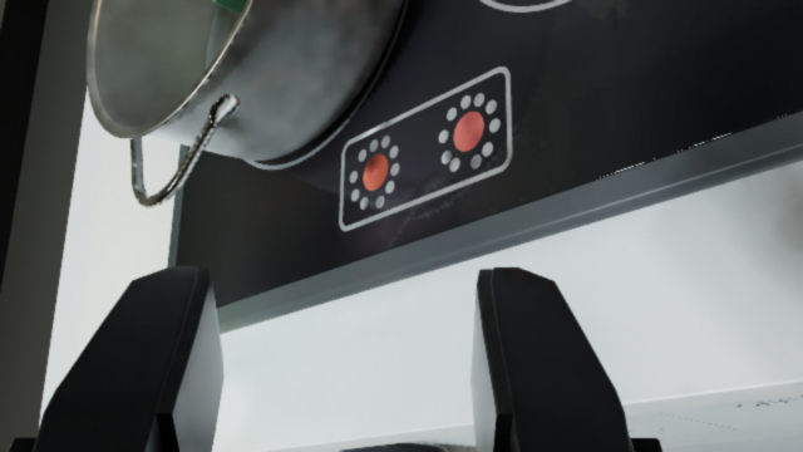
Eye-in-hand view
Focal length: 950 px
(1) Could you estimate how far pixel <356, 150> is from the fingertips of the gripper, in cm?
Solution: 12.7 cm.
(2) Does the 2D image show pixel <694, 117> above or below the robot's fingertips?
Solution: Above.
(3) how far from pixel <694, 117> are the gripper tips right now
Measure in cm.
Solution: 8.5 cm.
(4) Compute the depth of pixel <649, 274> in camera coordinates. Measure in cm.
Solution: 19.7 cm.
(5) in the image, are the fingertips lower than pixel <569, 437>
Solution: No.
